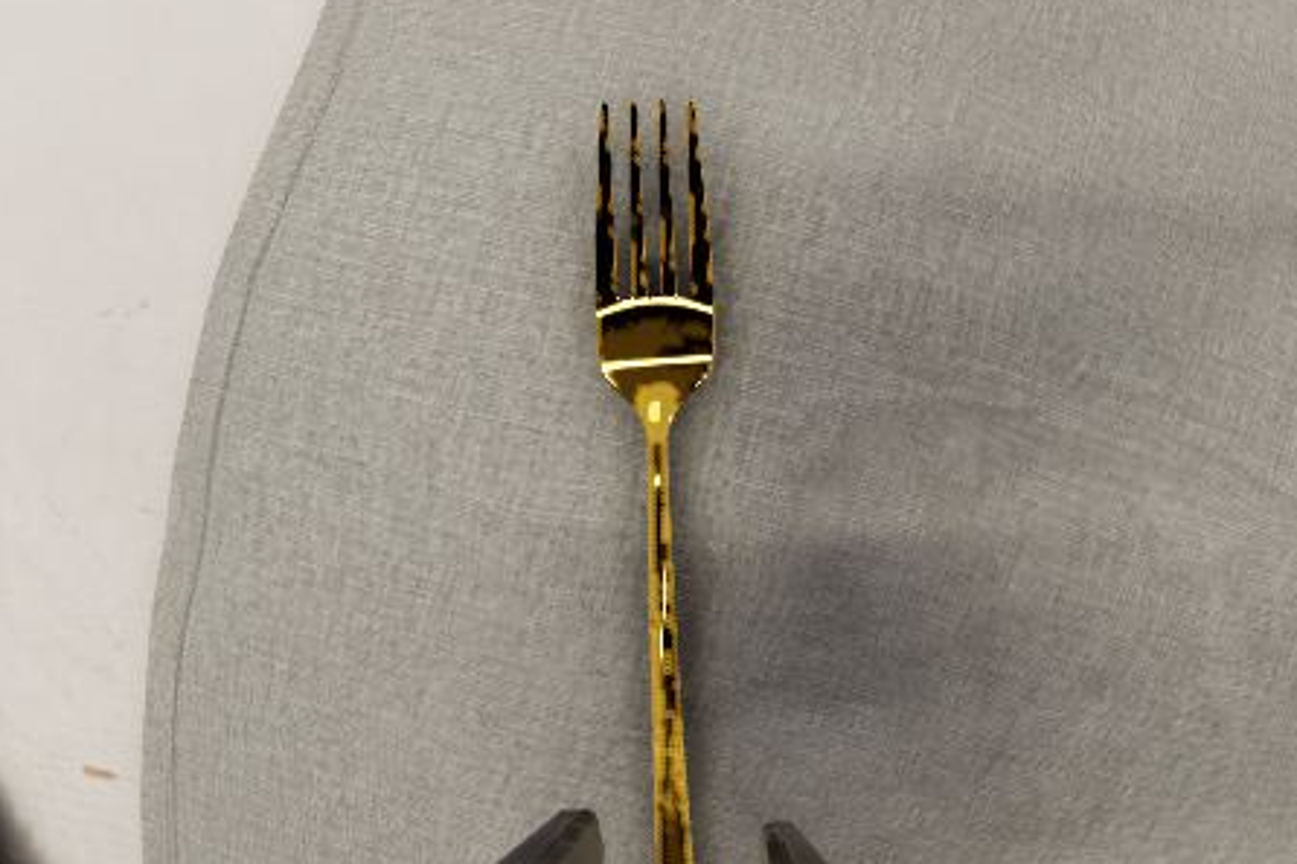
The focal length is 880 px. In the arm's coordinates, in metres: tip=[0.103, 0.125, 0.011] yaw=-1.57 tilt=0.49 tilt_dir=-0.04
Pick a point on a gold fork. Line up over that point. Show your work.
Gold fork: pixel (658, 333)
Spot straight below the gripper: (683, 689)
Gap right in the picture ≈ -0.003 m
Gap up in the picture ≈ 0.076 m
Picture right, in the arm's axes = (cos(yaw), sin(yaw)) = (cos(-1.57), sin(-1.57)) = (0.001, -1.000)
Picture up, in the arm's axes = (-sin(yaw), cos(yaw)) = (1.000, 0.001)
Move = gap right · picture right + gap up · picture up = -0.003 · (0.001, -1.000) + 0.076 · (1.000, 0.001) = (0.076, 0.003) m
Target = tip + move = (0.103, 0.125) + (0.076, 0.003) = (0.179, 0.128) m
Length of the move = √(0.076² + 0.003²) = 0.076 m
Already lined up (within 0.02 m)? 0.076 ≥ 0.02, so no
